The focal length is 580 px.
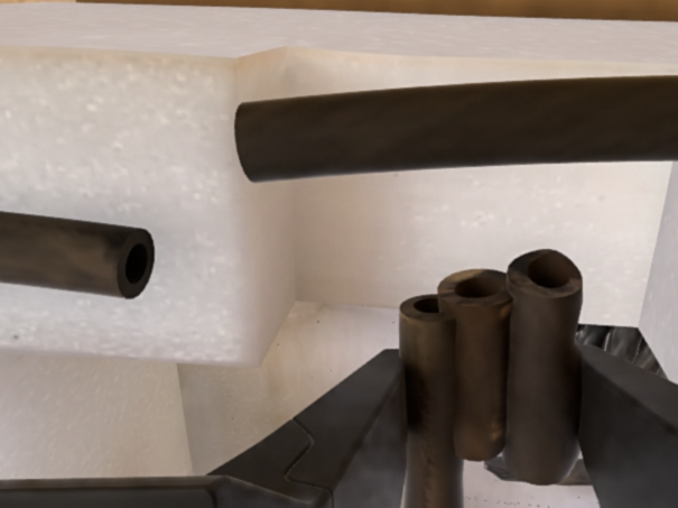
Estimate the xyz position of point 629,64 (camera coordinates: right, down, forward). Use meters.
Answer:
(0.054, -0.035, 0.101)

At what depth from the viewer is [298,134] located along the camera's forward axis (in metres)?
0.079

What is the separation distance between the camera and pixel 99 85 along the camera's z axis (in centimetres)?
9.4

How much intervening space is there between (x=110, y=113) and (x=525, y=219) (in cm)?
7.8

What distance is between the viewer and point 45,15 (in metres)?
0.174

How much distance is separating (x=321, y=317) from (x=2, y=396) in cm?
10.4

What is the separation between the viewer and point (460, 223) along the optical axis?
12.1 cm

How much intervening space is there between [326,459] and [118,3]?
0.739 ft

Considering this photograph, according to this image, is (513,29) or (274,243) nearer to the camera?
(274,243)

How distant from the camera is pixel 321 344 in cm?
24.0

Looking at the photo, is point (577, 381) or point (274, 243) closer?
point (577, 381)

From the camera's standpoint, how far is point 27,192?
10.6 cm

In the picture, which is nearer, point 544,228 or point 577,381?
point 577,381

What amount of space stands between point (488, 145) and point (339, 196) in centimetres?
5.3

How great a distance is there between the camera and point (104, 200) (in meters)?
0.104

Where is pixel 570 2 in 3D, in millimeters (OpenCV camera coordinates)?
(86, -93, 203)

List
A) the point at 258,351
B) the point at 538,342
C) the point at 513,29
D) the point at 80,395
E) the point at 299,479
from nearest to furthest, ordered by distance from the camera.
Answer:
the point at 299,479, the point at 538,342, the point at 258,351, the point at 513,29, the point at 80,395

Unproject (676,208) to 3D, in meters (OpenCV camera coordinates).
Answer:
(0.065, -0.009, 0.104)

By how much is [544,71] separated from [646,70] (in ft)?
0.062

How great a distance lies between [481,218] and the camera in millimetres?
119

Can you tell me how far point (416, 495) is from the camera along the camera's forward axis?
4.28 inches

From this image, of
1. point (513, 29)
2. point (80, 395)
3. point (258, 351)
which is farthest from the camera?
point (80, 395)
